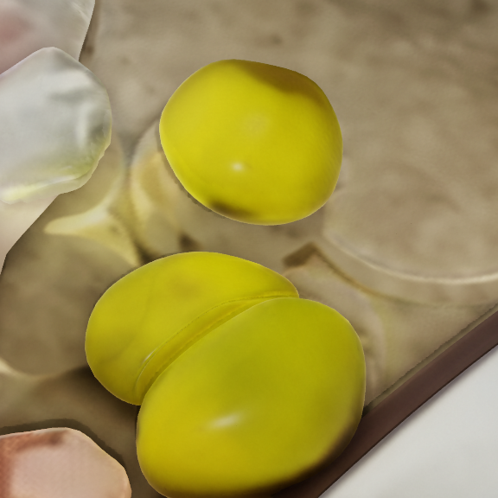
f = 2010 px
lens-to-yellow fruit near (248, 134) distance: 492 millimeters
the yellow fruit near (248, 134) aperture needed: 47 millimeters
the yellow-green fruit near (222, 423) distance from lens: 443 millimeters
